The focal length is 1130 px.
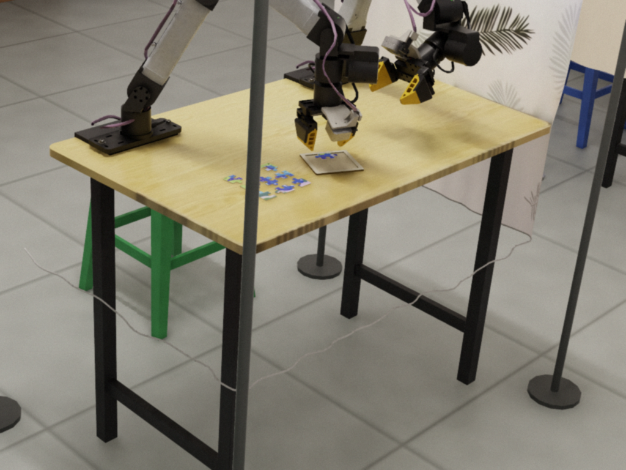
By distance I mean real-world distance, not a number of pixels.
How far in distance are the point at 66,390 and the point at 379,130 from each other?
1030mm

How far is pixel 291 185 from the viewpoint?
2.237 m

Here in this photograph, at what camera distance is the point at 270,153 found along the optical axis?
2373mm

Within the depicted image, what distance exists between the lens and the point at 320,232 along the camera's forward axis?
3399 mm

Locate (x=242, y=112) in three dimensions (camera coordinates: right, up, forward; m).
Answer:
(-0.160, 0.276, 2.565)

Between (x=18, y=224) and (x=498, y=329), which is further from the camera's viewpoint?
(x=18, y=224)

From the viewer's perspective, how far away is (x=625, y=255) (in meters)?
3.682

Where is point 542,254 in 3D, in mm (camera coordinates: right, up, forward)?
(739, -64, 3646)

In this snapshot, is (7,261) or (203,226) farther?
(7,261)

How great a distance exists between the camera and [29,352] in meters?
2.963

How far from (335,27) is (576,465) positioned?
1229 mm

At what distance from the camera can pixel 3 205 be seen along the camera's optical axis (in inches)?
145.22

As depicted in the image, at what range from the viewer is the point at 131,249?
3.072 m

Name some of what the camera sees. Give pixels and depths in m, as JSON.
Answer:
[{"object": "green stool", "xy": [165, 237], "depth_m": 2.961}]

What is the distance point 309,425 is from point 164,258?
0.592 metres

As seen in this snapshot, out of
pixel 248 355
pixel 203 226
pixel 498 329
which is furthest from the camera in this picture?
pixel 498 329

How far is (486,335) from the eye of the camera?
3192mm

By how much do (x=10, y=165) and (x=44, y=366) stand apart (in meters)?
1.254
